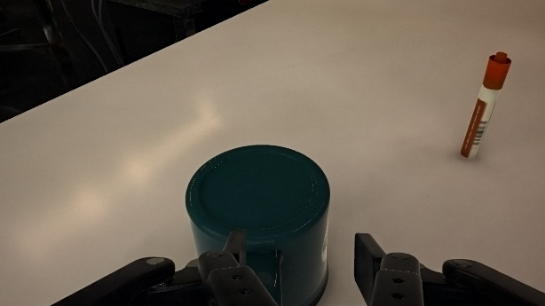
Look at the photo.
Query: how far is the marker seen at 472,149 from pixel 185,270 in real life
Reply in plain English.
Result: Roughly 37.7 cm.
Query: For pixel 497,230 and pixel 185,270, whose distance to the camera is larger? Reply in plain English.
Result: The farther one is pixel 497,230.
Query: From the camera's point of view, is the marker seen at 472,149 more than 17 cm away?
Result: yep
